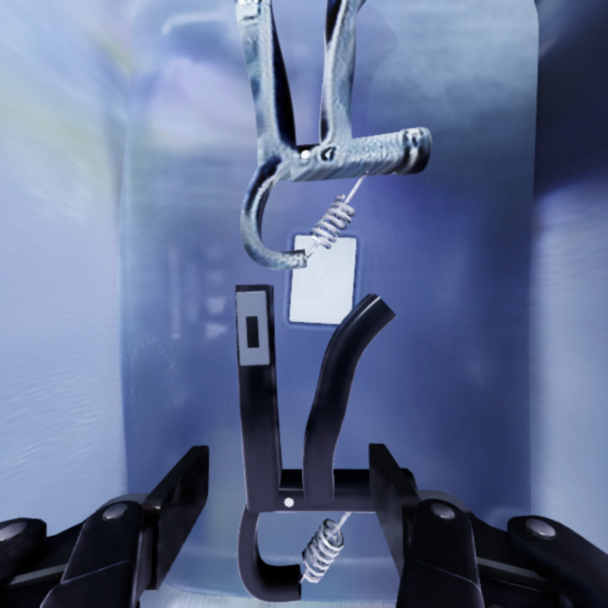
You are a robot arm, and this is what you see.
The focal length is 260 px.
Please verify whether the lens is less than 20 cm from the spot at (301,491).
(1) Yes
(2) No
(1)

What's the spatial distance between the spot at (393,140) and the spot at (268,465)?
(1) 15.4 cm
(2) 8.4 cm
(1)

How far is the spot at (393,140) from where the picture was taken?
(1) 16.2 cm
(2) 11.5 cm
(2)

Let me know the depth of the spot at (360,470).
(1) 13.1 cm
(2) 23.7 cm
(1)

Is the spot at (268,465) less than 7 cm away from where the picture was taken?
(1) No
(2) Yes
(1)

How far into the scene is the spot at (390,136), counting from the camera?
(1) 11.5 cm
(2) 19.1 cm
(1)

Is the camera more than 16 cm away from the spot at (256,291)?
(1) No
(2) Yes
(1)

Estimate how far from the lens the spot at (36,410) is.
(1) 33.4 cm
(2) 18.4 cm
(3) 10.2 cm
(3)

